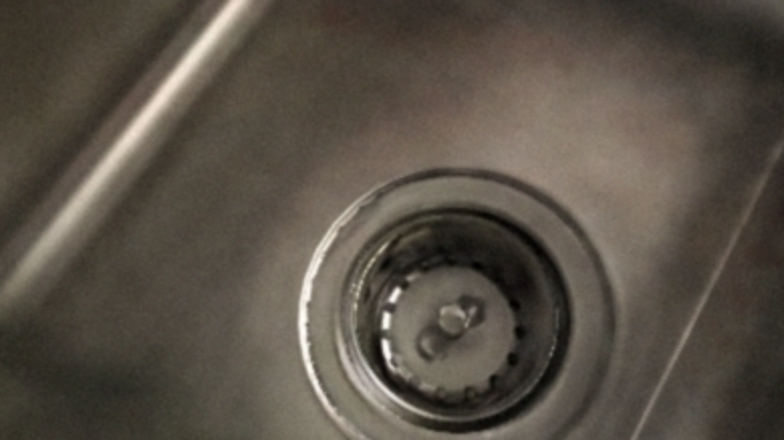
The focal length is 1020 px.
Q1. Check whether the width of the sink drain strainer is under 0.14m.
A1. Yes

